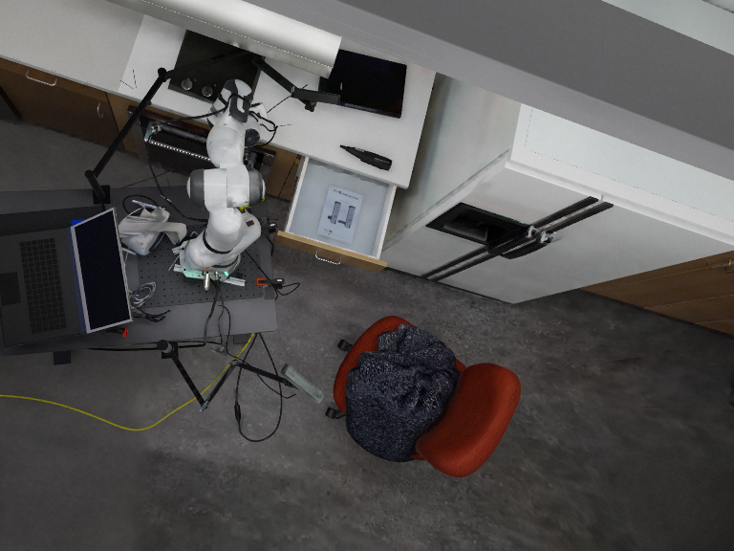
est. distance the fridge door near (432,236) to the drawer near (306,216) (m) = 0.5
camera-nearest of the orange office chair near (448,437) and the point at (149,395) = orange office chair near (448,437)
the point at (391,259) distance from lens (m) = 3.2
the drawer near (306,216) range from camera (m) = 2.7
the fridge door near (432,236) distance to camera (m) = 2.7
